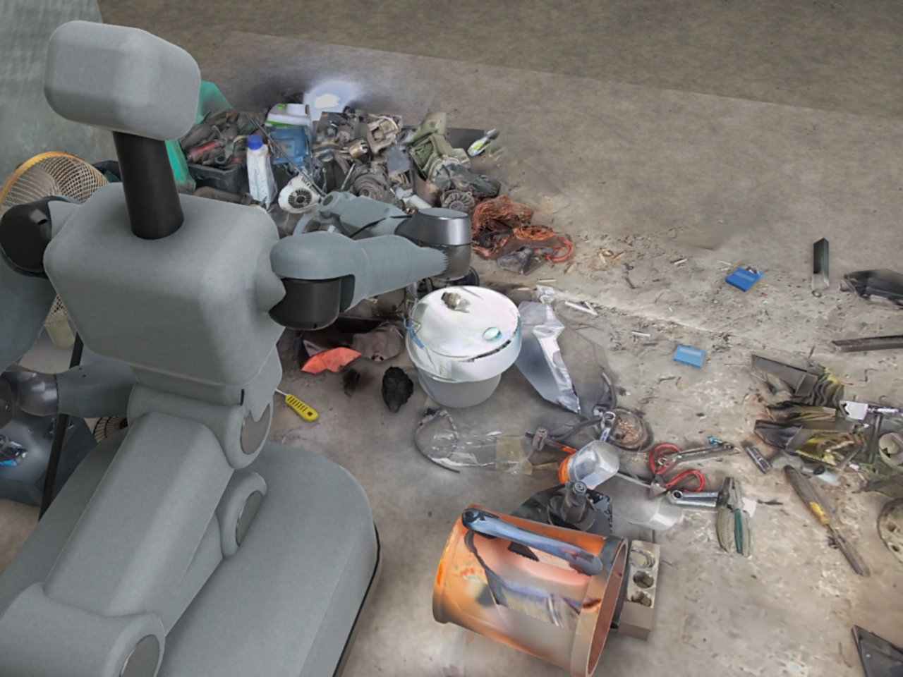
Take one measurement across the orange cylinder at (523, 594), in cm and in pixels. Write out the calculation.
Real size ≈ 21.1 cm
Endpoints: (509, 645), (544, 524)
Apparent size = sqrt((544 - 509)^2 + (645 - 524)^2) = 126 px
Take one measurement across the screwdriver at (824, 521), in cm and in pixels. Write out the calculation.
Real size ≈ 26.0 cm
Endpoints: (785, 465), (860, 573)
Apparent size = sqrt((860 - 785)^2 + (573 - 465)^2) = 131 px
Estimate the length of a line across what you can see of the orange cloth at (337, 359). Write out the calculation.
Real size ≈ 12.8 cm
Endpoints: (304, 365), (356, 357)
Apparent size = sqrt((356 - 304)^2 + (365 - 357)^2) = 53 px
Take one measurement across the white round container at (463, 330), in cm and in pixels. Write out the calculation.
Real size ≈ 27.7 cm
Endpoints: (463, 285), (463, 407)
Apparent size = 407 - 285 = 122 px
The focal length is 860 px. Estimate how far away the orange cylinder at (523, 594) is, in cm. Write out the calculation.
Distance from the camera = focal length * real size / apparent size = 860 * 21.1 / 126 = 144.0 cm
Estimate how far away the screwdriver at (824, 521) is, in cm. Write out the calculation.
Distance from the camera = focal length * real size / apparent size = 860 * 26.0 / 131 = 170.7 cm
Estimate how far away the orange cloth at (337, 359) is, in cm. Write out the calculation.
Distance from the camera = focal length * real size / apparent size = 860 * 12.8 / 53 = 207.7 cm
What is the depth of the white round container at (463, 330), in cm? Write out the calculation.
Distance from the camera = focal length * real size / apparent size = 860 * 27.7 / 122 = 195.3 cm
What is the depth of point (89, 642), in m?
1.160
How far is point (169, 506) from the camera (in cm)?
128.4
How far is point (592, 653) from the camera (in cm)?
153.1
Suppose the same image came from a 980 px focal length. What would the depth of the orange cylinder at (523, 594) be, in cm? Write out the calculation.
Distance from the camera = focal length * real size / apparent size = 980 * 21.1 / 126 = 164.1 cm
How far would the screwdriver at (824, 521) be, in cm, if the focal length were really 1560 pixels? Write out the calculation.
Distance from the camera = focal length * real size / apparent size = 1560 * 26.0 / 131 = 309.6 cm
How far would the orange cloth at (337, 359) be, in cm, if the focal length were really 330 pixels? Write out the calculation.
Distance from the camera = focal length * real size / apparent size = 330 * 12.8 / 53 = 79.7 cm
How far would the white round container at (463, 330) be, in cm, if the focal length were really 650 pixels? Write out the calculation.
Distance from the camera = focal length * real size / apparent size = 650 * 27.7 / 122 = 147.6 cm
